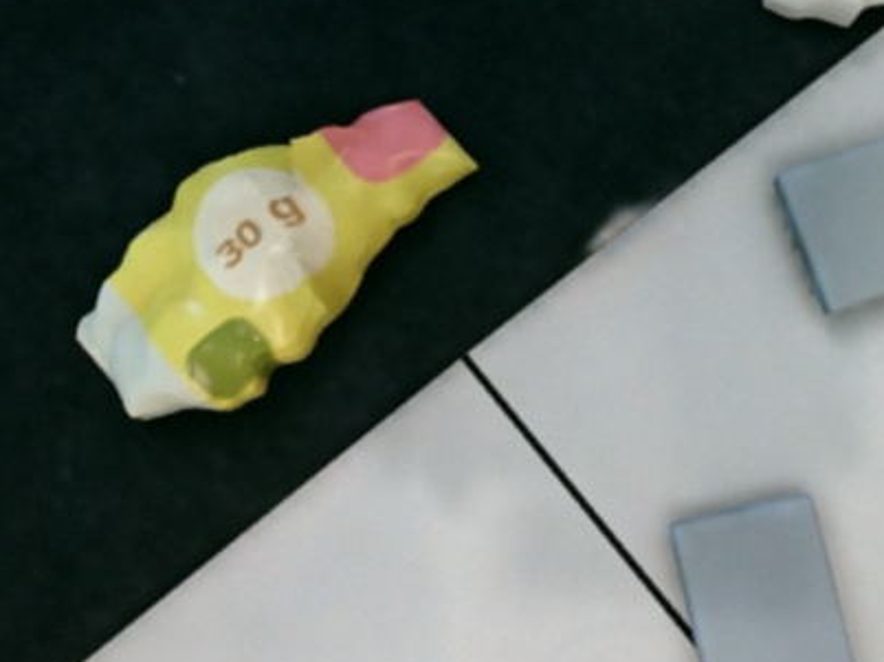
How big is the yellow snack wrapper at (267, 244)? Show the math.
Physical size: about 13.0 cm
Edge pixels: (123, 402), (396, 103)
Size in pixels = sqrt((396 - 123)^2 + (402 - 103)^2) = 405 px
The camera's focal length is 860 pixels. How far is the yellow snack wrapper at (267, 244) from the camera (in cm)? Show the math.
Distance = focal length * physical size / size in pixels = 860 * 13.0 / 405 = 27.6 cm
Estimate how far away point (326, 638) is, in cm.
27.7
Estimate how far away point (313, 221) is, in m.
0.268
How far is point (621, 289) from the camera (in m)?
0.290
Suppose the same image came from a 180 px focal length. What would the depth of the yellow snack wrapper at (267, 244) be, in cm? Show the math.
Distance = focal length * physical size / size in pixels = 180 * 13.0 / 405 = 5.8 cm
